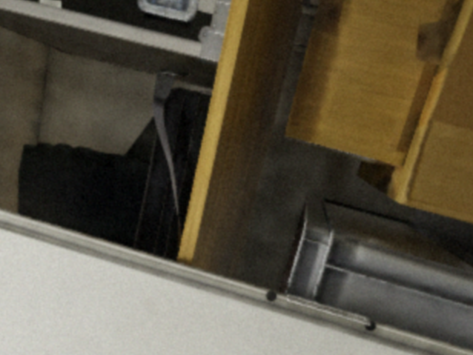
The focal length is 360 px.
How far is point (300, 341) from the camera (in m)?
0.514
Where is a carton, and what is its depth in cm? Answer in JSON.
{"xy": [392, 39], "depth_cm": 51.5}
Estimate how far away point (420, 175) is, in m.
0.507
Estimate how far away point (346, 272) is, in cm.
54.4
